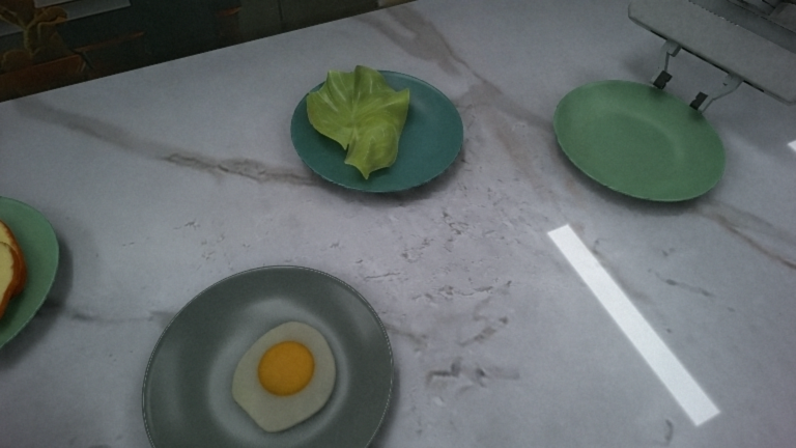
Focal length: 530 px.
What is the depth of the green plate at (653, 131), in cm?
53.0
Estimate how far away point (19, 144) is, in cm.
53.4
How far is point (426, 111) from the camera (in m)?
0.581
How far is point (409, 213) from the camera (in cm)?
50.9
